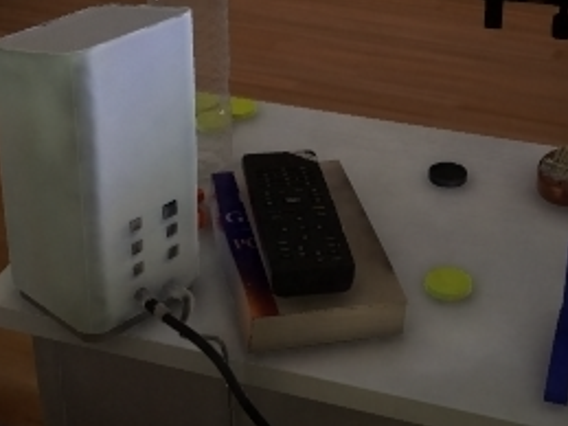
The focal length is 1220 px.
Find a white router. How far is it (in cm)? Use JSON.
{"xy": [99, 163], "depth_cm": 75.3}
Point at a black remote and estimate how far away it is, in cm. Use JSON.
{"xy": [308, 216], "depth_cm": 85.5}
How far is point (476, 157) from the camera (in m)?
1.03
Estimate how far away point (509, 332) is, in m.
0.82
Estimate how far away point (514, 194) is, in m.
0.98
